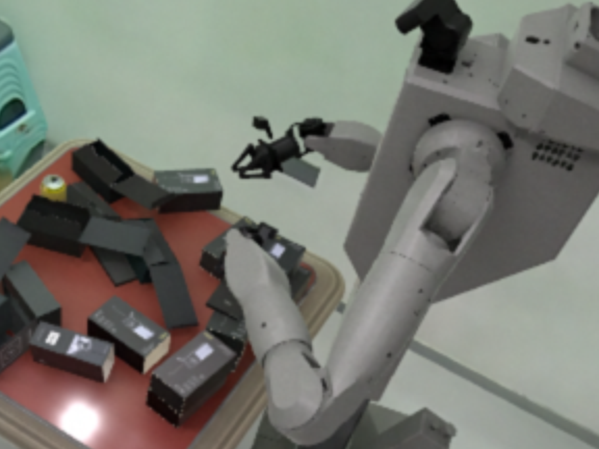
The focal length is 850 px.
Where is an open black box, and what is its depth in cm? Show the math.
Location: (75, 233)
Edge pixels: (19, 216), (145, 249)
Span in the image = sqrt((145 - 19)^2 + (249 - 216)^2) = 130 px
Real span: about 33.6 cm
Depth = focal length * real span / span in the image = 850 * 33.6 / 130 = 219.7 cm
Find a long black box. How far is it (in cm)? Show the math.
Location: (175, 310)
Edge pixels: (139, 284), (178, 262)
Span in the image = sqrt((178 - 139)^2 + (284 - 262)^2) = 45 px
Real span: about 11.4 cm
Depth = focal length * real span / span in the image = 850 * 11.4 / 45 = 215.3 cm
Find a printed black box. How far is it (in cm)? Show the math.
Location: (146, 341)
Edge pixels: (95, 311), (160, 357)
Span in the image = sqrt((160 - 95)^2 + (357 - 311)^2) = 80 px
Real span: about 19.3 cm
Depth = focal length * real span / span in the image = 850 * 19.3 / 80 = 205.1 cm
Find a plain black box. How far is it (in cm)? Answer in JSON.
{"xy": [40, 302], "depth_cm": 201.7}
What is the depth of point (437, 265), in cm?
138.1
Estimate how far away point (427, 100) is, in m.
1.46
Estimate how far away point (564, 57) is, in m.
1.36
